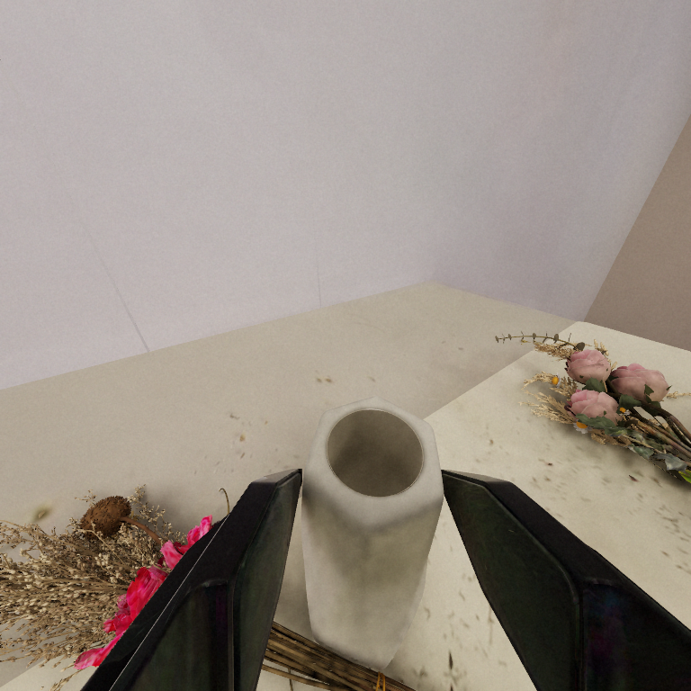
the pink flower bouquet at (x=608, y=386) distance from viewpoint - 266 mm
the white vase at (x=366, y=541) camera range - 61 mm
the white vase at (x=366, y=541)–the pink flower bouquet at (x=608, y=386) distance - 350 mm
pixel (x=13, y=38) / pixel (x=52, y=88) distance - 43 mm
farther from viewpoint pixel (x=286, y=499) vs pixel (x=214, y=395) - pixel (x=214, y=395)
